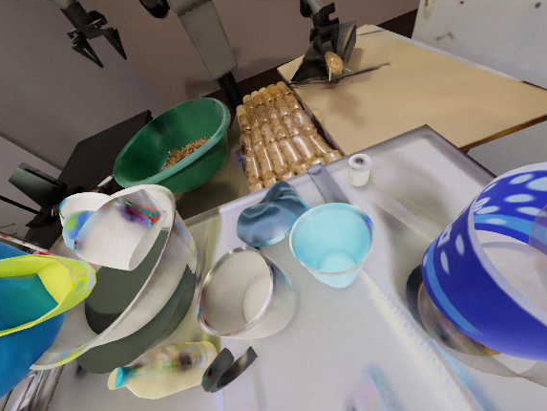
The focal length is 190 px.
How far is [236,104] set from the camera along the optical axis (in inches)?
51.88

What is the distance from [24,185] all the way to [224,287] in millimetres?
1178

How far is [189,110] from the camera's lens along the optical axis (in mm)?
907

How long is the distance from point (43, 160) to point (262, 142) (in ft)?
4.971

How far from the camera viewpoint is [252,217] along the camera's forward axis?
34.1 centimetres

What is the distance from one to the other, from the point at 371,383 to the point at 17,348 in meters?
0.374

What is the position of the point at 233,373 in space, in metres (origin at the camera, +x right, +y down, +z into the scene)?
(-0.045, 0.191, 0.217)

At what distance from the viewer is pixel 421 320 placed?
199 mm

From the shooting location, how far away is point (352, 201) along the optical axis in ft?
1.093

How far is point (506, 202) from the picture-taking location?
0.421 feet

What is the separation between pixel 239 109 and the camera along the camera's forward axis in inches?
38.65

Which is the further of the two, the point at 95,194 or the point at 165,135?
the point at 165,135

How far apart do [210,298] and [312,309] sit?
14.1 centimetres

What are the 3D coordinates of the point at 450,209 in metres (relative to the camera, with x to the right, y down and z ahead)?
(0.262, 0.006, 0.278)

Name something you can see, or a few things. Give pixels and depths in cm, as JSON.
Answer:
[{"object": "crumpled blue cloth", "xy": [280, 210], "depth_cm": 32.3}, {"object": "steel mug", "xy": [240, 302], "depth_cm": 28.5}, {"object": "large blue container", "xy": [505, 314], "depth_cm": 8.9}, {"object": "large green basin", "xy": [136, 159], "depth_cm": 85.2}, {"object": "light blue plastic cup", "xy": [335, 258], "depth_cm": 29.2}]

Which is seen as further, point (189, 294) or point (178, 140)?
point (178, 140)

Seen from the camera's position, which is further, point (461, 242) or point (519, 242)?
point (519, 242)

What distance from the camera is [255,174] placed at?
2.109 feet
